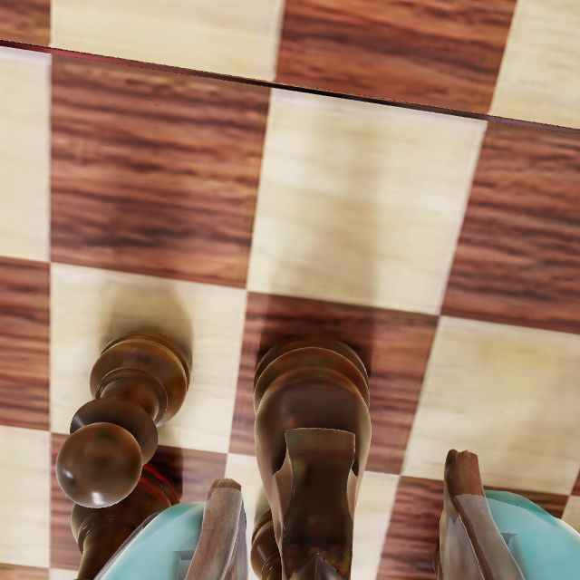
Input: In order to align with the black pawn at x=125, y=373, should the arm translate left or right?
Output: left
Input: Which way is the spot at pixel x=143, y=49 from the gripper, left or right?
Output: left
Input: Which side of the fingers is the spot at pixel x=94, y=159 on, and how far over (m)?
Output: left 0.038 m
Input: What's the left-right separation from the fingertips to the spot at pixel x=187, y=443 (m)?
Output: left 0.028 m
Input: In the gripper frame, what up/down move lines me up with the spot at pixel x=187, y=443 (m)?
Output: down 0.018 m
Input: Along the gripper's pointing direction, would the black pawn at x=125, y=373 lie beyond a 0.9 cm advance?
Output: yep
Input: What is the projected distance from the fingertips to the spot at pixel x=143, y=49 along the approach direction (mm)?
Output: approx. 37 mm
